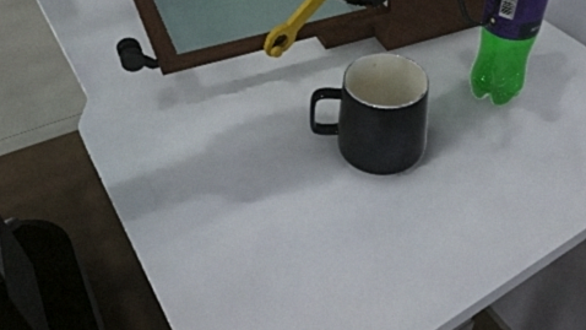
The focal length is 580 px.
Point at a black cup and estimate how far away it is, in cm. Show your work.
Location: (378, 136)
Edge pixels: (308, 114), (427, 114)
Size in the image = 427 − 308 = 119 px
Physical size ≈ 11.6 cm
Distance from the camera = focal length × physical size ÷ size in the image = 580 × 11.6 ÷ 119 = 56.5 cm
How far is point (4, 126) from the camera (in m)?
1.611
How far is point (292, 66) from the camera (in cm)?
71.0
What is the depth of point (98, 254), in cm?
132.2
